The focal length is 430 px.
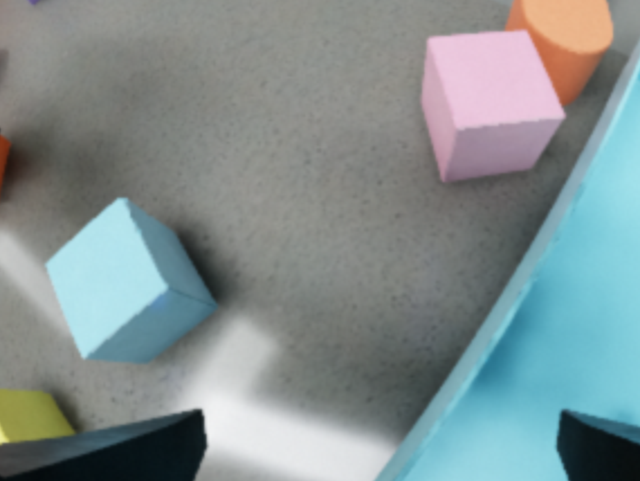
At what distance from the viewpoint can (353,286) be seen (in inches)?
8.70

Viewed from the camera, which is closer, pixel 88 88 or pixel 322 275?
pixel 322 275

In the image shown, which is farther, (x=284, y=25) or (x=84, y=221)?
(x=284, y=25)

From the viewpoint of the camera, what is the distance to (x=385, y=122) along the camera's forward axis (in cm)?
24.6

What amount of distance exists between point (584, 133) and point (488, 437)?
188mm

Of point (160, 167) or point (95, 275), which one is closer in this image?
point (95, 275)

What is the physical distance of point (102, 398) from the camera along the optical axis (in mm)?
225

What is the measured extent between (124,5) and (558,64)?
1.152 feet

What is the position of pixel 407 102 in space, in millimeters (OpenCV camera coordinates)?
(51, -84, 248)

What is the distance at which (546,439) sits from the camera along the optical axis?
0.583ft

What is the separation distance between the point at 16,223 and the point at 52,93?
0.114 metres

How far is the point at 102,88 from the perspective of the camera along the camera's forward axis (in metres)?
0.294

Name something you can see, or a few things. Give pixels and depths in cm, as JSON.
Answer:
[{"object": "pink block", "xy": [479, 133], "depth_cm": 18.0}, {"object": "blue block", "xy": [147, 302], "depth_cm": 17.3}]

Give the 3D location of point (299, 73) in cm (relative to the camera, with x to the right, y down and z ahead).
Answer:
(-1.5, -10.8, 26.6)

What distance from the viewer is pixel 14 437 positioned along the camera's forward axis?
0.172 metres

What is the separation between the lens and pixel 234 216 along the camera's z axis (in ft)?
0.797

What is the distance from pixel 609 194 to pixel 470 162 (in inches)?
3.54

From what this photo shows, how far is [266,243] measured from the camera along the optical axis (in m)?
0.235
